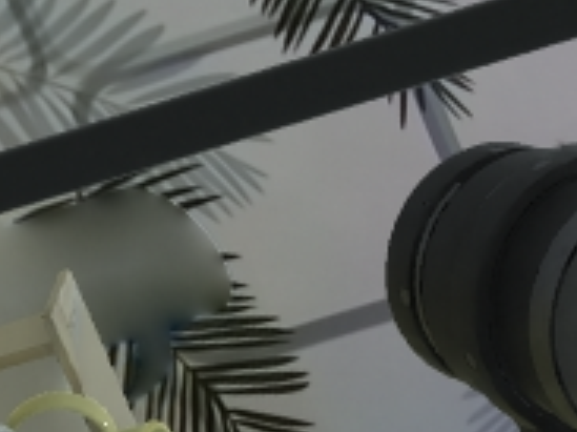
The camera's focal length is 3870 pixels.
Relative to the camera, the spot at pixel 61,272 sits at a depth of 2.21 m.
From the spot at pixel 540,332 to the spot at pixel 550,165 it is 0.07 m.
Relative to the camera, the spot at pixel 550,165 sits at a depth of 1.40 m.
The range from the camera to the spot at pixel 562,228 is 1.37 m.
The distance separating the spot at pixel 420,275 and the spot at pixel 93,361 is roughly 0.78 m.
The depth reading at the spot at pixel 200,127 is 1.36 m.
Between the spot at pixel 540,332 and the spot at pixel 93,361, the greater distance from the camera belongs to the spot at pixel 93,361.
